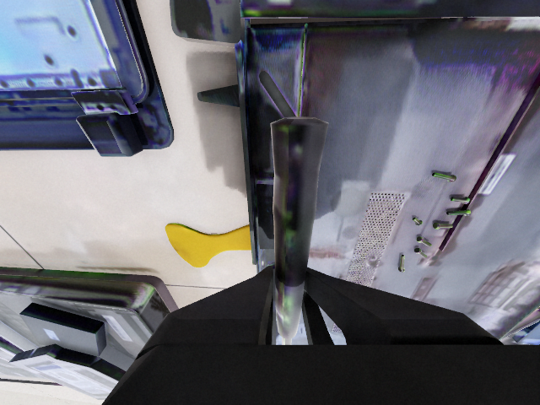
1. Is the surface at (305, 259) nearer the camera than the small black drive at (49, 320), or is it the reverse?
surface at (305, 259)
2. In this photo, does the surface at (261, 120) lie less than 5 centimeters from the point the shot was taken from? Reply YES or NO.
NO
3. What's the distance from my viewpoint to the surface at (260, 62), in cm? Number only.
8.7
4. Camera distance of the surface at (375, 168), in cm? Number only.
10.8
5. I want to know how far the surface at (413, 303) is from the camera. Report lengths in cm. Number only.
4.3
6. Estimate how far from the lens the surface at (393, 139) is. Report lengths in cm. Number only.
10.0
